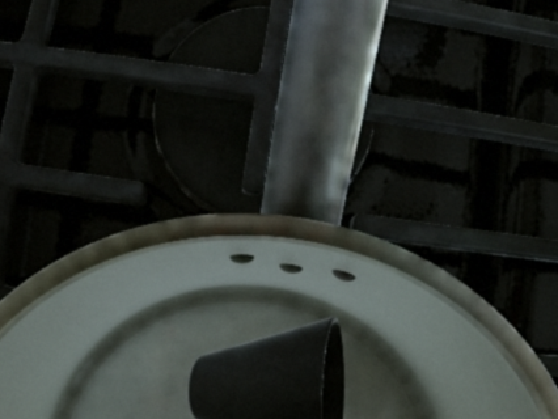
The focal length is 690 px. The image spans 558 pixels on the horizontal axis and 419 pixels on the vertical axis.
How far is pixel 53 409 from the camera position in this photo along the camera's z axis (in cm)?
24.8

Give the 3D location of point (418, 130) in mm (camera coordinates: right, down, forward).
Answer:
(72, -41, 348)

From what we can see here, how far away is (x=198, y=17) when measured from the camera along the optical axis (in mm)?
347

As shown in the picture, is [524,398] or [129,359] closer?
[524,398]

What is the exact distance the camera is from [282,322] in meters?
0.263

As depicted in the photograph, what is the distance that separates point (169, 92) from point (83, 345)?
127 mm

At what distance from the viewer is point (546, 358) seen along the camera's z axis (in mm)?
273

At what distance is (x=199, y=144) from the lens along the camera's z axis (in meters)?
0.310

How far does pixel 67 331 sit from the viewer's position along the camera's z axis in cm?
21.2

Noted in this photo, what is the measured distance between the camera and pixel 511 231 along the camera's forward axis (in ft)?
1.060

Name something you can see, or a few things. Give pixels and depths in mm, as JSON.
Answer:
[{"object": "black measuring scoop", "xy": [279, 405], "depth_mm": 125}]

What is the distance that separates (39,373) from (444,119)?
0.188 meters

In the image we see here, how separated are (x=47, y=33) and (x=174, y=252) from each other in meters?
0.153

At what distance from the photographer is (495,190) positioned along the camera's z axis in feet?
1.094

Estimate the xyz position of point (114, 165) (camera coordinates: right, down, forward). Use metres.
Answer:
(-0.082, -0.021, 0.338)

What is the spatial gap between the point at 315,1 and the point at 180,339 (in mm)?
140

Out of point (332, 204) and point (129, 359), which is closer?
point (332, 204)
